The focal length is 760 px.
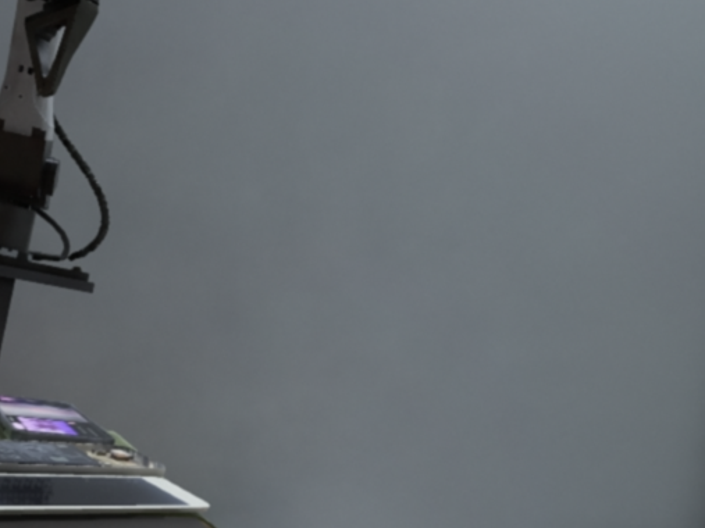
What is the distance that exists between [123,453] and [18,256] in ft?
1.194

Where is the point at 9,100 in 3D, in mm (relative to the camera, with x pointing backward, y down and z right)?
(-809, -175, -368)

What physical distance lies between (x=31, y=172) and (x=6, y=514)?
50.7 cm

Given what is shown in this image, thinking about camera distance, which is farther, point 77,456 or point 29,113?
point 29,113

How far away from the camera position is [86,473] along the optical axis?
0.501 meters

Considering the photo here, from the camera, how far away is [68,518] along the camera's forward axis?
0.418 metres

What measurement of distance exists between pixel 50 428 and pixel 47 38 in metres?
0.309

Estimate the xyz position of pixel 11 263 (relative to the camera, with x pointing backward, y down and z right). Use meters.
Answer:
(-0.828, -0.001, -0.377)

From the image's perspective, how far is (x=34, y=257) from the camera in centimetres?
86.3

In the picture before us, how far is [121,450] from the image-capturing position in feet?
1.913

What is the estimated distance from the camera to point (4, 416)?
1.972 feet

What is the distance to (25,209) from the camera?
2.770 ft

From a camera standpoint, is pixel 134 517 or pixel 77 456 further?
pixel 77 456

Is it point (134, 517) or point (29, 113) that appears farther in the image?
point (29, 113)

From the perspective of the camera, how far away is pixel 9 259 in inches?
32.56

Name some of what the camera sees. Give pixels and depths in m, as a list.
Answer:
- white phone (113, 493): 0.464 m
- charging phone (18, 416): 0.618 m

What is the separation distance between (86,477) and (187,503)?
7.3 cm

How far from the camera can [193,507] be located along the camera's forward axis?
47.1cm
